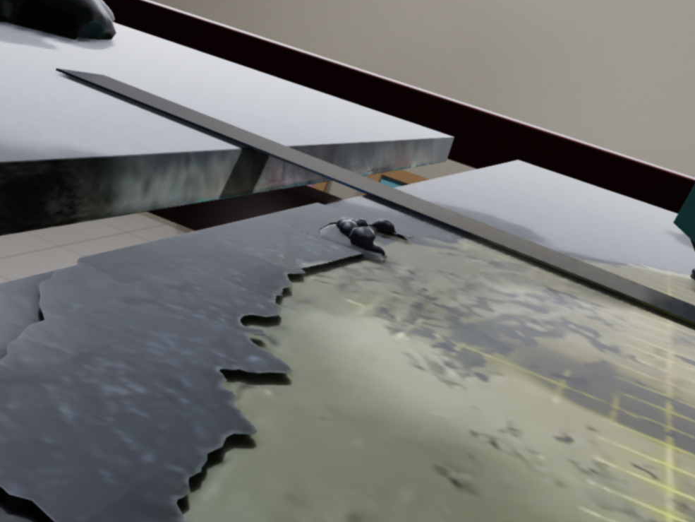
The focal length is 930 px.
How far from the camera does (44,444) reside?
0.10 m

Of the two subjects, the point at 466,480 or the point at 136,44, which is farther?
the point at 136,44

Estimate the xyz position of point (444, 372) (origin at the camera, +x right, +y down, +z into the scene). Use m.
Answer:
(0.016, 0.019, 0.158)

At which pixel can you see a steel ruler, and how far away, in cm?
[277,152], 32.1 cm

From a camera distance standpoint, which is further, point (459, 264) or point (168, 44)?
point (168, 44)

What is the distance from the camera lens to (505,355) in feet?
0.58

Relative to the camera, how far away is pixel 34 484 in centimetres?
8.7

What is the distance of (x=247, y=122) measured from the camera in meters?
0.39

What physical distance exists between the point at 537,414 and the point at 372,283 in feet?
0.19

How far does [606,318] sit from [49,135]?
15.2 centimetres

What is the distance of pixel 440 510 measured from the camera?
0.11m

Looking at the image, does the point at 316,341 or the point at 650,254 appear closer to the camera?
the point at 316,341

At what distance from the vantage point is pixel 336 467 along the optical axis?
112 millimetres

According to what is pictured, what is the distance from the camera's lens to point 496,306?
0.698ft

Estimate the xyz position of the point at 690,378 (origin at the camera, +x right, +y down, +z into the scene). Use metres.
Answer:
(0.075, 0.026, 0.204)

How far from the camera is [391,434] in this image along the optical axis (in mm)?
126

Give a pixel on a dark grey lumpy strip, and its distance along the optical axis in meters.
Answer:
(347, 227), 0.230 meters

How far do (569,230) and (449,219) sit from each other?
91 mm

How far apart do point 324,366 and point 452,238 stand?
5.50 inches
